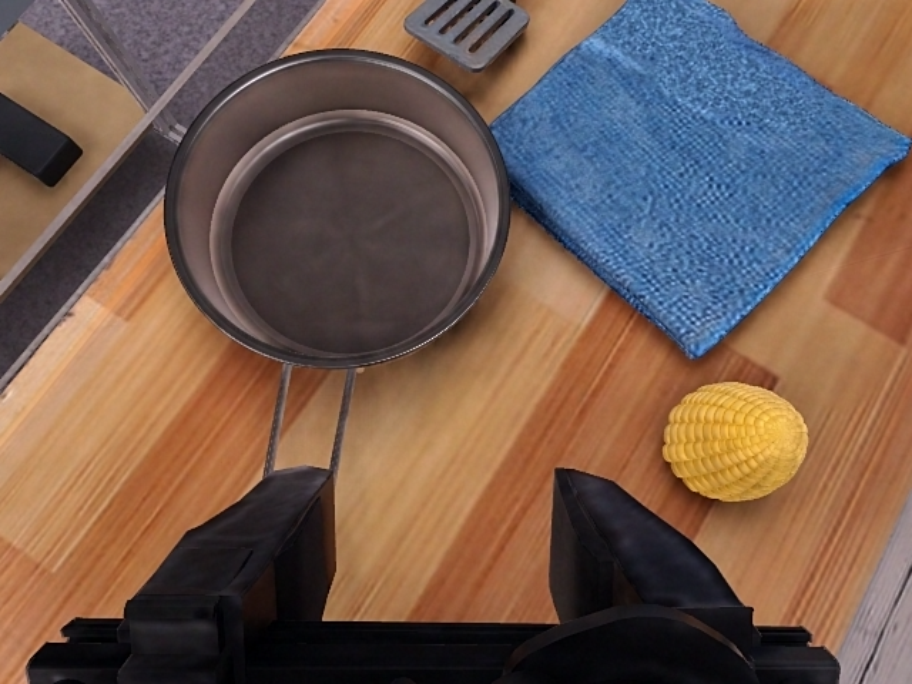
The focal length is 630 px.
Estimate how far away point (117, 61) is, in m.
0.659
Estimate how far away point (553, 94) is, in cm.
21.4
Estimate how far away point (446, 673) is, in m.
0.079
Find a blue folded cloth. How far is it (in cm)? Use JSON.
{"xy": [661, 203], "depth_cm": 20.6}
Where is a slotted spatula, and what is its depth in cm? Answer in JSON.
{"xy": [419, 14], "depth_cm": 21.3}
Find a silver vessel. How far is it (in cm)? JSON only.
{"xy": [385, 194], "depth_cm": 21.1}
